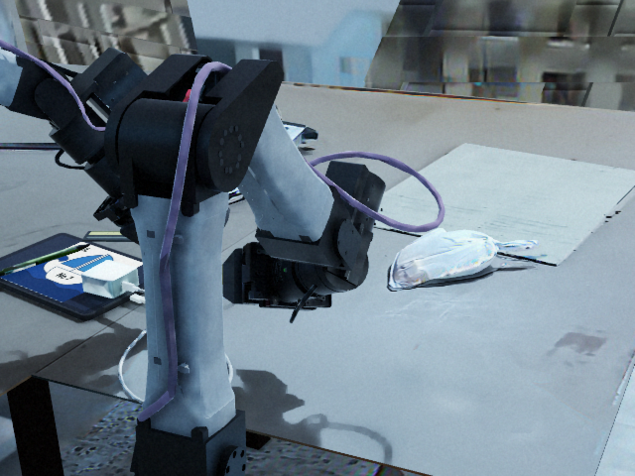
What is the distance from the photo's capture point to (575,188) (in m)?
1.720

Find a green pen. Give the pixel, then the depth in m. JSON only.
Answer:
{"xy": [14, 269], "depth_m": 1.517}

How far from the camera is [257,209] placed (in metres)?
0.978

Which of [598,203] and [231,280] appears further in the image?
[598,203]

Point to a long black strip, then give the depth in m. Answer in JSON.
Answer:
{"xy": [6, 146], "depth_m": 2.062}

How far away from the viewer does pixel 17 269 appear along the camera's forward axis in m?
1.517

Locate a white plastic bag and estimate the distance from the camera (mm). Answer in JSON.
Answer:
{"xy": [425, 265], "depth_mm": 1449}

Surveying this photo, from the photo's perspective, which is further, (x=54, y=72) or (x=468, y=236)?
(x=468, y=236)

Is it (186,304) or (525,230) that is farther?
(525,230)

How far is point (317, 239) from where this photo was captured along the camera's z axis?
100.0 centimetres

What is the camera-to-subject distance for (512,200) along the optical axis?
1.688m

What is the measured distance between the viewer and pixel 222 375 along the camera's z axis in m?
0.883

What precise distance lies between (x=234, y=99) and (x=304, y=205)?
0.191m

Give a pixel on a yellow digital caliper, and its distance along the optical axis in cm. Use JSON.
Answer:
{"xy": [105, 236], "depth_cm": 142.4}

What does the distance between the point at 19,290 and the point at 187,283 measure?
0.707 metres

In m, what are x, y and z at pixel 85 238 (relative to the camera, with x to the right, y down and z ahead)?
(-0.303, 0.001, 1.444)

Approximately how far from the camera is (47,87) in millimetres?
1198

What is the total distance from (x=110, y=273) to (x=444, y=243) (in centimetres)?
44.1

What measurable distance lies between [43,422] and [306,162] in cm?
107.5

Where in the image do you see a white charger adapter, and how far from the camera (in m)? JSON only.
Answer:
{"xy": [101, 275], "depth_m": 1.441}

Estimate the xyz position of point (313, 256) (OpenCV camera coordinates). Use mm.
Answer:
(-4, 17, 1023)

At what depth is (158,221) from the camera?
0.821 meters
